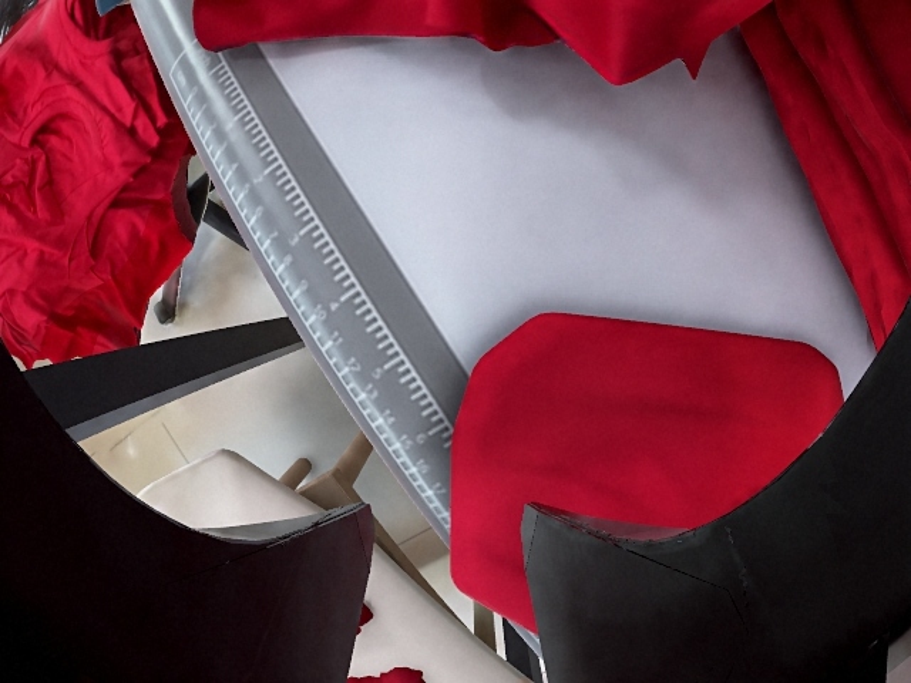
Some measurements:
Q1. How far ahead, along the approach direction, is the surface at (147, 363) from the gripper fingers? A rough figure will do. Write numbers in words.
A1. nine inches

Q2. sideways + vertical offset from gripper axis to the surface at (463, 518)
A rough figure will do. Write numbers in words.
A2. right zero inches, then down one inch

Q3. Measure the sideways offset of the surface at (147, 363) from the jaws. A rough figure will do. Write numbers in words.
A3. left eleven inches

Q4. Compute the x-y correction (tool frame, no approach) needed to point the gripper at the surface at (506, 512). A rough figure will do. Write numbers in words.
A4. right one inch, then down one inch

